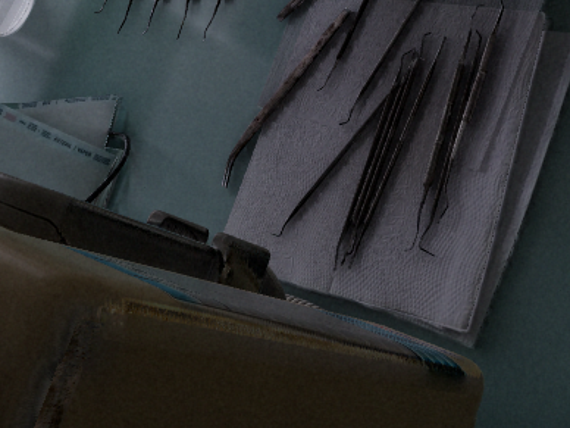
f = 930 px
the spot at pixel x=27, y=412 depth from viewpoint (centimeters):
26.3
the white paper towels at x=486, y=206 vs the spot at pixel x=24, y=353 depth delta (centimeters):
31.7
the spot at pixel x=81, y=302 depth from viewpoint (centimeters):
26.6
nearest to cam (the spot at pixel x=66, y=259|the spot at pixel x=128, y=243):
spot at pixel x=66, y=259
